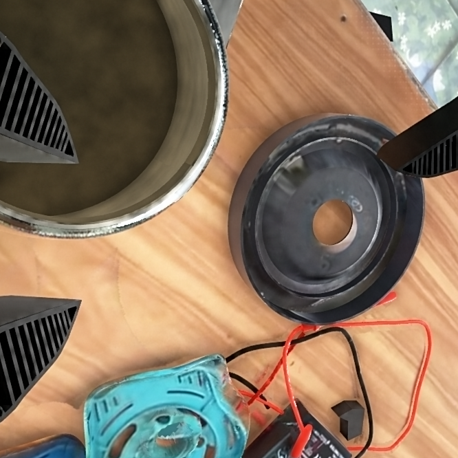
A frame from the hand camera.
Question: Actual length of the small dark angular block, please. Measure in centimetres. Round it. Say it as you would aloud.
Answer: three centimetres

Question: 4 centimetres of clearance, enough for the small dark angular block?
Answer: yes

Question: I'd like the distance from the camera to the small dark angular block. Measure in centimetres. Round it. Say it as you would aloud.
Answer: fifty centimetres

